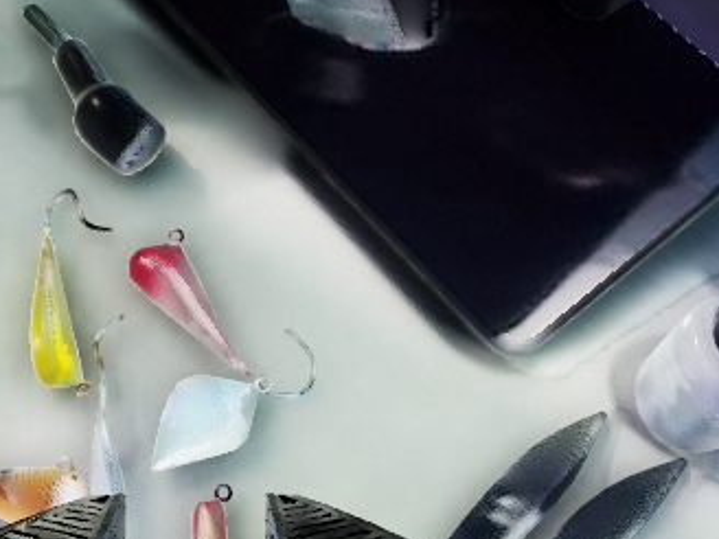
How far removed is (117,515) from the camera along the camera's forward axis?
0.648ft

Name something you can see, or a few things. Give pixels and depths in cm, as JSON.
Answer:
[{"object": "black thread snips", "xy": [597, 531], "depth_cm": 30.8}, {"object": "white nail polish bottle", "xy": [685, 377], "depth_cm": 30.1}]

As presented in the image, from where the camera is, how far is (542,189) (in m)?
0.341

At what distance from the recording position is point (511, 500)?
1.007 feet

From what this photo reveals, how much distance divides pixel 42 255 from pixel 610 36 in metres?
0.179

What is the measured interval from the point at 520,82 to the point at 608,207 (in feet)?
0.147

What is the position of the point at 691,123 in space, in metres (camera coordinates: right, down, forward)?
(0.094, -0.042, 0.355)

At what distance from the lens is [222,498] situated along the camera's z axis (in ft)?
0.967

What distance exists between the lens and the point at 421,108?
0.348 meters

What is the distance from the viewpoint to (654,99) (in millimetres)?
357

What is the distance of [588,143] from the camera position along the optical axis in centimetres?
34.9

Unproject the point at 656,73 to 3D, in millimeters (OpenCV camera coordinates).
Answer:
(86, -58, 361)

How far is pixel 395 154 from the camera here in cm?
34.1
